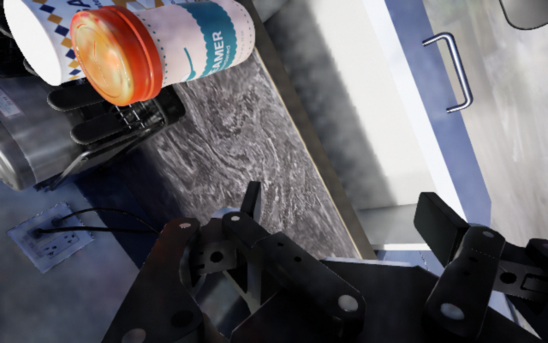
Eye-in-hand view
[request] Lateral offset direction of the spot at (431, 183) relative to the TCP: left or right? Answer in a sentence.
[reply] The answer is right.
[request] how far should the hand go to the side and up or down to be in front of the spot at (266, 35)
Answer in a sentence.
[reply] The move is 60 mm to the left and 104 mm up.
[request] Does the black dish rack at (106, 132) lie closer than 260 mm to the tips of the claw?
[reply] No.
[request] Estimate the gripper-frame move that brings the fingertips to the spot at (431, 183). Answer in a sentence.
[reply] In the tool frame, the offset from the fingertips to the spot at (431, 183) is 223 mm to the right, 125 mm down and 307 mm forward.
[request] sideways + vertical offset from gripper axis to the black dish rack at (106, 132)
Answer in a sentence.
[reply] The in-plane displacement from the gripper axis to the black dish rack at (106, 132) amounts to 278 mm to the left and 17 mm down.
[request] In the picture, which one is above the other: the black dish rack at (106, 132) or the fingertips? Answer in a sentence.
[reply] The black dish rack at (106, 132) appears above the fingertips in the picture.
